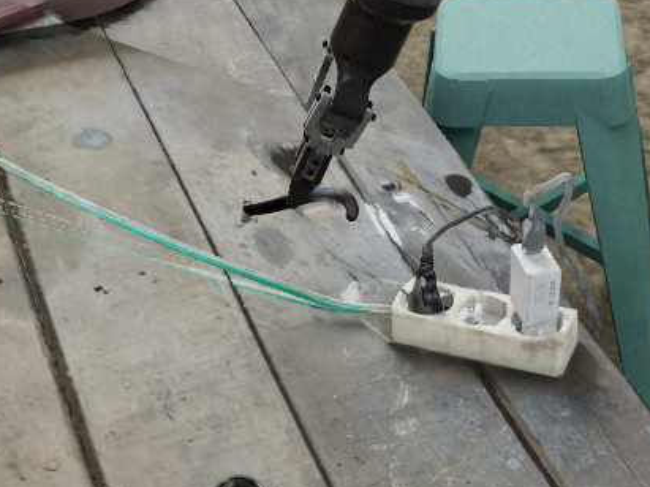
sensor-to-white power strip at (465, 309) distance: 1.29 meters
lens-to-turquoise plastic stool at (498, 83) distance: 1.95 meters
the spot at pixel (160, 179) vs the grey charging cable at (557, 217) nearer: The grey charging cable at (557, 217)
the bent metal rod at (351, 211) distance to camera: 1.25 meters
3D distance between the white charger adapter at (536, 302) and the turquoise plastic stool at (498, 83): 0.75 meters
